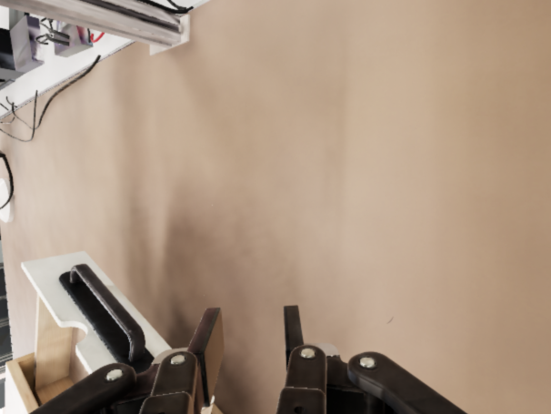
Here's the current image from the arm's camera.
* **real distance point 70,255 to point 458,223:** 20.1 inches
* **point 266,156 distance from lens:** 16.8 inches
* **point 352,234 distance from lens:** 14.2 inches
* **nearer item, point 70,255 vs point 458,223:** Point 458,223
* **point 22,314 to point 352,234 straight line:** 52.7 inches
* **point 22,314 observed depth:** 47.8 inches
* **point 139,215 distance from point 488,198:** 22.0 inches
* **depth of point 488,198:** 11.0 inches
